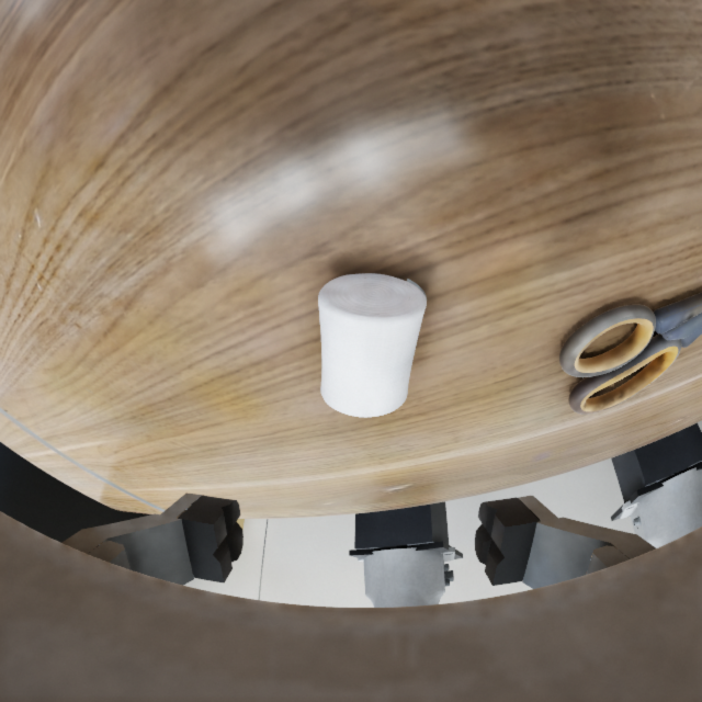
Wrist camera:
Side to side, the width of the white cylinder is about 3 cm.
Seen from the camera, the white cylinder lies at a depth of 10 cm.
